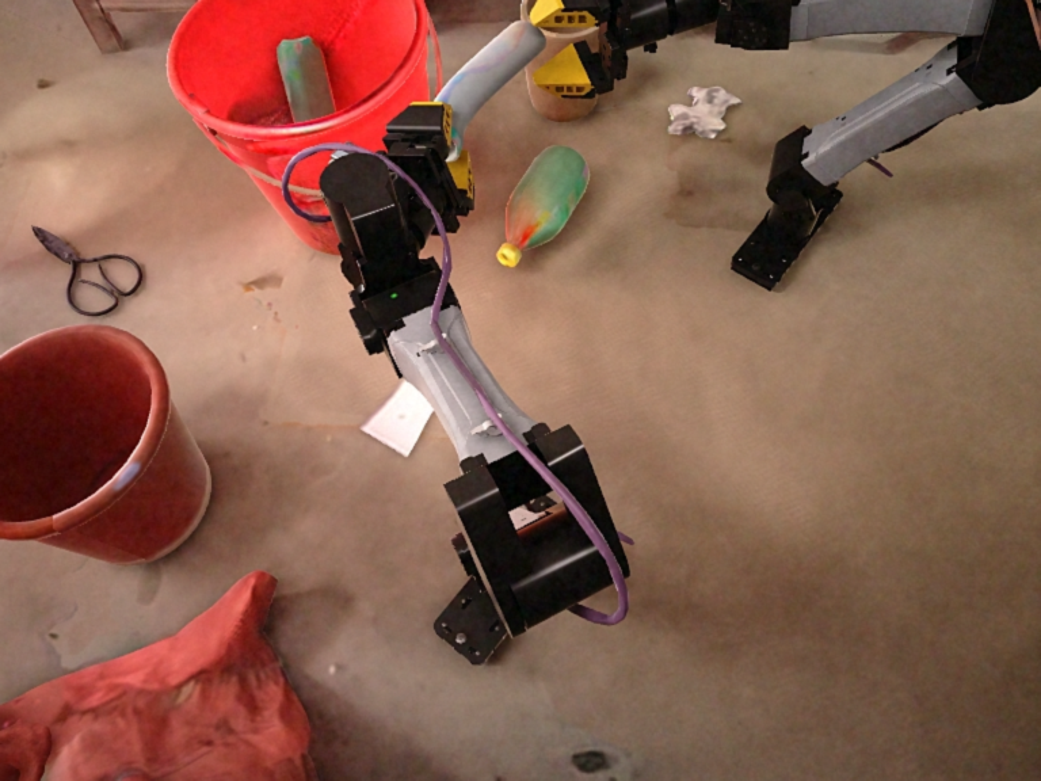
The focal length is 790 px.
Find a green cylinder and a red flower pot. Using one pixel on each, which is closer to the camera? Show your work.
Green cylinder: pixel (298, 52), depth ≈ 104.9 cm
Red flower pot: pixel (136, 452), depth ≈ 77.1 cm
Depths: 77.1 < 104.9
Closer to the camera: red flower pot
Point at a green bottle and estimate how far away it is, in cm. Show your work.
Position in the image: (557, 171)
Edges: (519, 181), (569, 215)
Size in the image = √((569 − 519)² + (215 − 181)²) = 60 px
True size ≈ 8.4 cm
Depth = focal length × true size ÷ size in the image = 790 × 8.4 ÷ 60 = 110.6 cm
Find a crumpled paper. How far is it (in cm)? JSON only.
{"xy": [704, 111], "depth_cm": 123.2}
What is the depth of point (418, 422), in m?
1.010
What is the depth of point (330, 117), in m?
0.877
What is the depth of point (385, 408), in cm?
102.1
